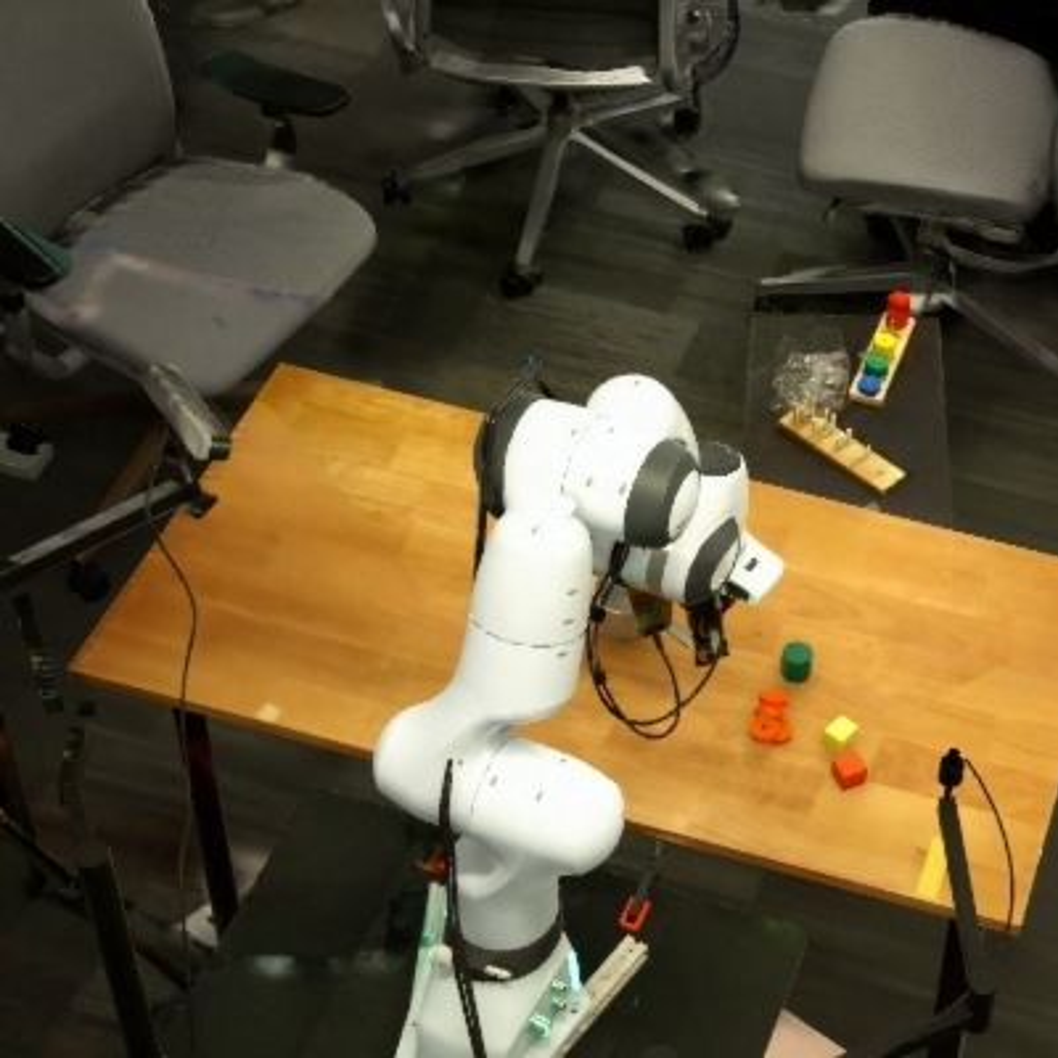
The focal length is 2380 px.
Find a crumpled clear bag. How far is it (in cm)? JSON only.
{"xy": [802, 376], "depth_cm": 370.1}
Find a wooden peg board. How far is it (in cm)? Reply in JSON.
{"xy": [847, 456], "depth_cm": 362.3}
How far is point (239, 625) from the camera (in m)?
2.999
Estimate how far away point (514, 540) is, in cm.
215.2
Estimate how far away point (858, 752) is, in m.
2.921
